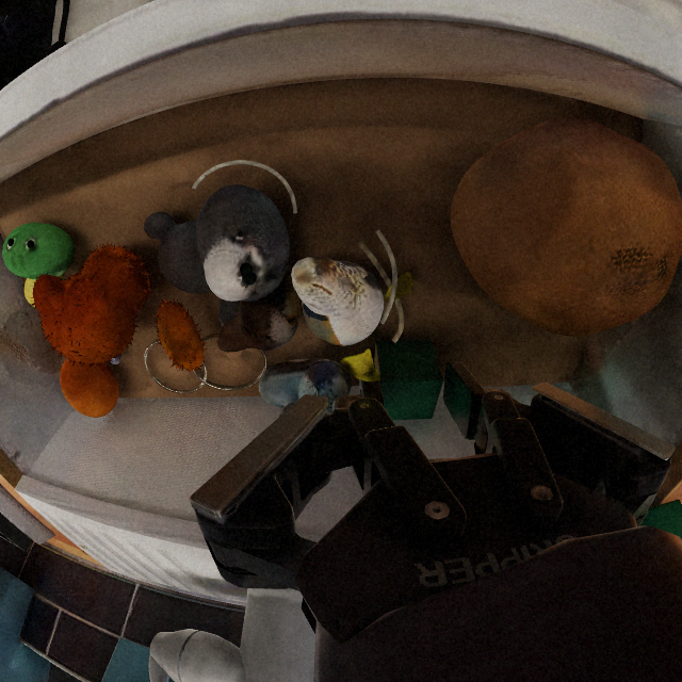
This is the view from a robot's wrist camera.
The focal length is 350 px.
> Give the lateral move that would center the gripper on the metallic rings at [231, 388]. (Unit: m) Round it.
About 0.10 m to the left, I think.
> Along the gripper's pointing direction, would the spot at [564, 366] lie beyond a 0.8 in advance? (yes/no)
No.
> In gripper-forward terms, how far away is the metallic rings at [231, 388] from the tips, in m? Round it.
Approx. 0.02 m.
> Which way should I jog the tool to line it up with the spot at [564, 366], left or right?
Pretty sure it's right.
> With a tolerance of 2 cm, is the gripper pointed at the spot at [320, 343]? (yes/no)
No.
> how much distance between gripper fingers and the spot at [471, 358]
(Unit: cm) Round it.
I'd put it at 4 cm.
